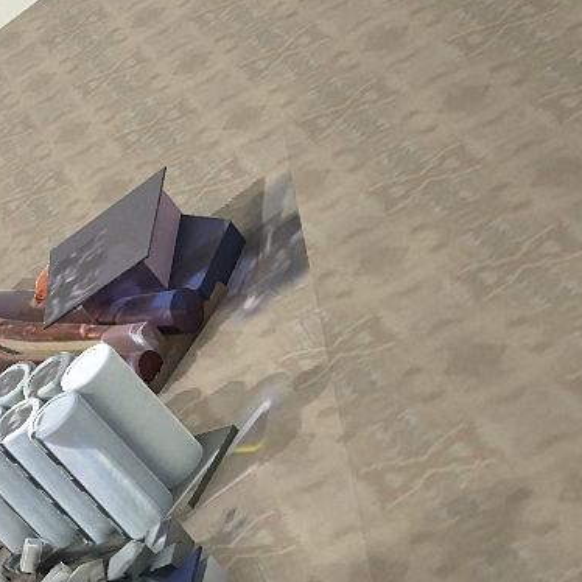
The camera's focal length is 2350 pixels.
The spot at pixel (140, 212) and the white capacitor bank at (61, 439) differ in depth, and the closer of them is the white capacitor bank at (61, 439).
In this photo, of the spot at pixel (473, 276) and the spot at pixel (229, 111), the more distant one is the spot at pixel (229, 111).
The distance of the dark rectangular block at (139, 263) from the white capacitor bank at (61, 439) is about 0.22 meters.
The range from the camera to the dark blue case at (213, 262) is 1.48 meters.
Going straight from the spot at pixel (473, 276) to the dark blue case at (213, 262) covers 0.24 meters.
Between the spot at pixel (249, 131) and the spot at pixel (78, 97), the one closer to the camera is the spot at pixel (249, 131).
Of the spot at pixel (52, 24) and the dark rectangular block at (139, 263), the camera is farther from the spot at pixel (52, 24).
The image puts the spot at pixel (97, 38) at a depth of 2.02 meters.
